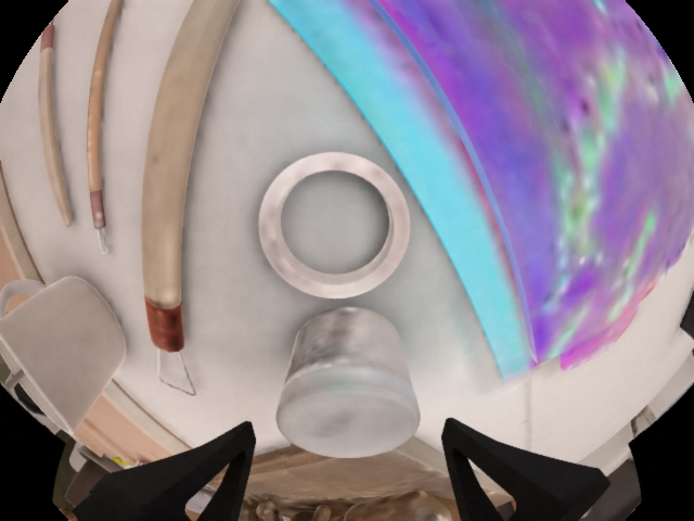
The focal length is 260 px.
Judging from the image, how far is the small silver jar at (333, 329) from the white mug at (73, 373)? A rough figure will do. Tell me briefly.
I'd say 6 inches.
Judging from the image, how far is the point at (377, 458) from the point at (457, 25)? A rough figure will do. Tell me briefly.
I'd say 10 inches.
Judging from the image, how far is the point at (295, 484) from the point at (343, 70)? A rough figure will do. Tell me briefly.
I'd say 12 inches.
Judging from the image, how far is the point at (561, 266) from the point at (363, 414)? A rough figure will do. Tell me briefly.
I'd say 5 inches.
